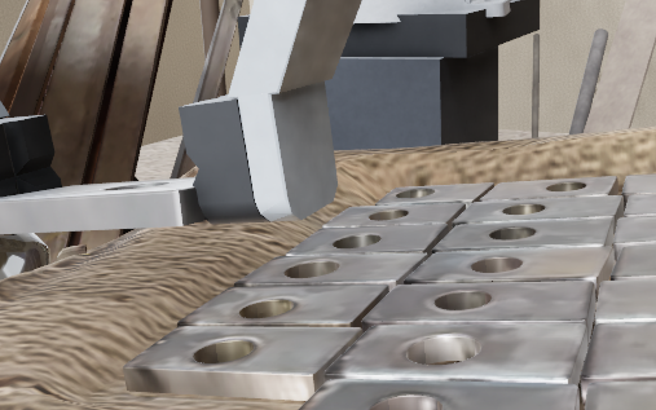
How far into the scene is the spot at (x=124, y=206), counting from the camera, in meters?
roughly 0.135 m
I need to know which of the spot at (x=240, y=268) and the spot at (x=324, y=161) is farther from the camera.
the spot at (x=240, y=268)
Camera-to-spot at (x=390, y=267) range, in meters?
roughly 0.222 m
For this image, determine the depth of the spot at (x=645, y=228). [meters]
roughly 0.224 m
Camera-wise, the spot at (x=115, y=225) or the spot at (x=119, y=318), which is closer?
the spot at (x=115, y=225)
